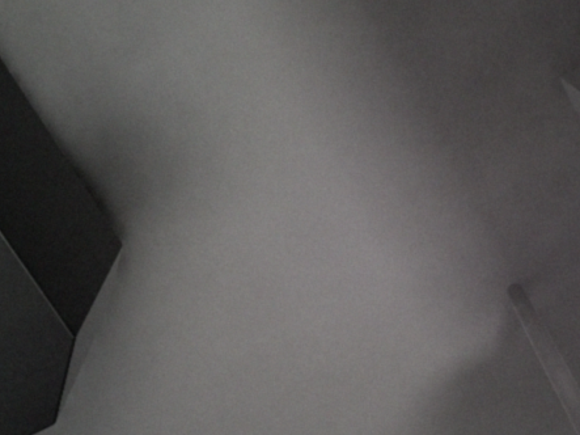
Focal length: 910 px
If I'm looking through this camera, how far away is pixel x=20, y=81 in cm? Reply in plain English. 94.2 centimeters.
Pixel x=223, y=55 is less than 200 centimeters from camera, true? Yep.
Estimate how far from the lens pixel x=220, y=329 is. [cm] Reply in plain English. Close to 103.5 centimeters.
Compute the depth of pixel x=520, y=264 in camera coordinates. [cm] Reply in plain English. I'd say 100.3 centimeters.
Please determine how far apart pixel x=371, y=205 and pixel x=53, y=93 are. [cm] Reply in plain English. 35.3 centimeters
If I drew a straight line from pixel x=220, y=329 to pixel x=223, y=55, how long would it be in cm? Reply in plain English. Best guess: 31.0 centimeters.
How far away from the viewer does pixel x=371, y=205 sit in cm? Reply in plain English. It's 98.2 centimeters away.
